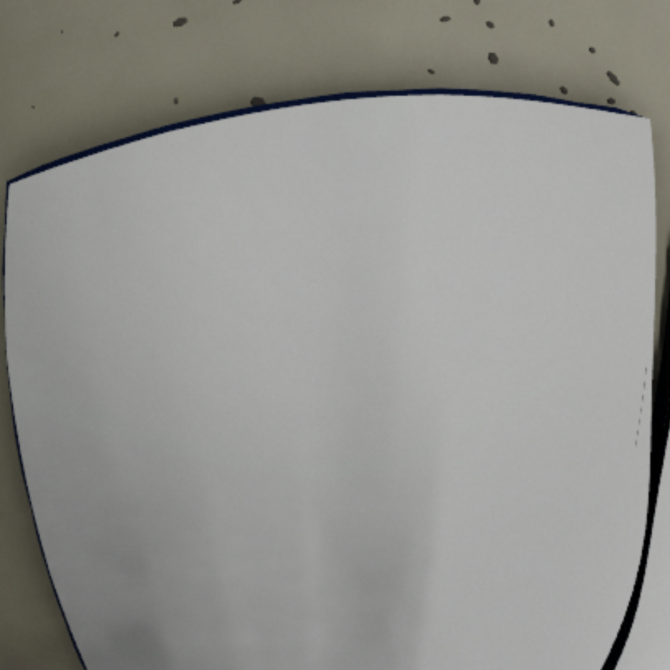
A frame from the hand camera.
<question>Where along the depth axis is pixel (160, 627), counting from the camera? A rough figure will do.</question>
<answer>5 in.</answer>
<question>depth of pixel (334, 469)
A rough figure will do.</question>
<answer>4 in.</answer>
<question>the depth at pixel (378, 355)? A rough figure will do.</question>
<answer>4 in.</answer>
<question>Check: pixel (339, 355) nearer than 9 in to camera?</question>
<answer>Yes.</answer>
